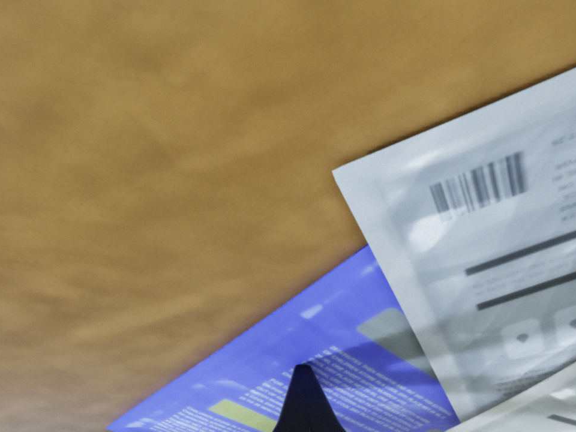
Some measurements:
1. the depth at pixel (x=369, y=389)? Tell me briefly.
Pixel (x=369, y=389) sits about 131 millimeters away.
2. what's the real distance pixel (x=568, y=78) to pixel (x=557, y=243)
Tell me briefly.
They're about 42 millimeters apart.
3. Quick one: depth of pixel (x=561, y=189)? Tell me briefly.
That's 78 millimeters.
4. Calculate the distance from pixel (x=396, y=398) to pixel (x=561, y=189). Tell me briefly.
93 millimeters or so.
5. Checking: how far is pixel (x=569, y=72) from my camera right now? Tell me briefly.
Looks like 62 millimeters.
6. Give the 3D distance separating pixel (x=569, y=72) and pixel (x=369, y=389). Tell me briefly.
~111 millimeters
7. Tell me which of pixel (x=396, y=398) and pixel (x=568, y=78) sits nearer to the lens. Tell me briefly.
Pretty sure it's pixel (x=568, y=78).
